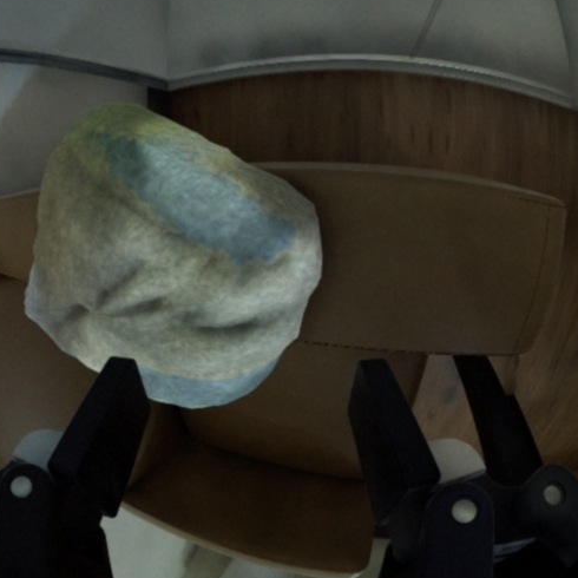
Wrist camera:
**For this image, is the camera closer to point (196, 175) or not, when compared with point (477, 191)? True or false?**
True.

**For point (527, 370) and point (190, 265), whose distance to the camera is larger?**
Point (527, 370).

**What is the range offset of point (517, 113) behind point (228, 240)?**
About 464 mm.

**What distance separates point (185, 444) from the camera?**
About 678 mm.

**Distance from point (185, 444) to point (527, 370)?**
About 1215 mm.

